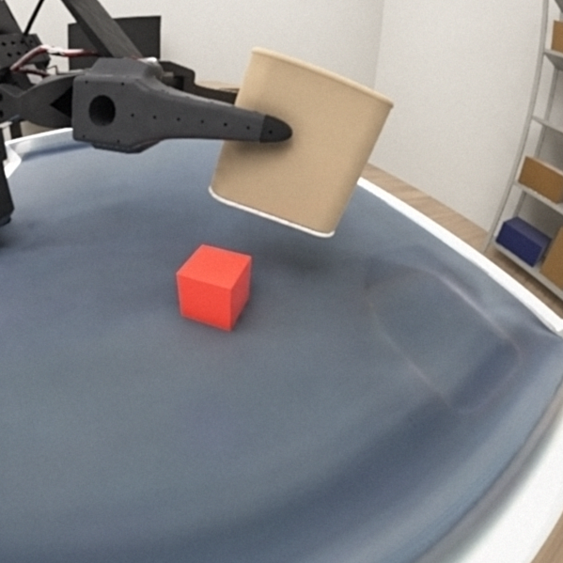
<question>I'd like to know which is nearer the camera: the point at column 11, row 407 or the point at column 421, row 277.</question>
<answer>point at column 11, row 407</answer>
<question>Estimate how far from the lens the beige container at column 275, row 180 is. (in centimeters) Number only.</question>
<answer>14.9</answer>
<question>Guess how far the red cube at column 228, row 275 is from the lens. (in centimeters) Number only.</question>
<answer>15.5</answer>
<question>Tell me which of the point at column 223, row 313 and the point at column 194, row 531 sits nearer to the lens.</question>
<answer>point at column 194, row 531</answer>
<question>What's the camera depth reading for the point at column 43, row 115? (in centimeters) Number only.</question>
<answer>11.2</answer>
<question>What's the z-distance of the point at column 513, row 472 from the camera? (in centimeters) Number only.</question>
<answer>8.8</answer>
<question>Where along the depth axis is the point at column 139, row 482, counting from the camera? (in centimeters) Number only.</question>
<answer>9.7</answer>
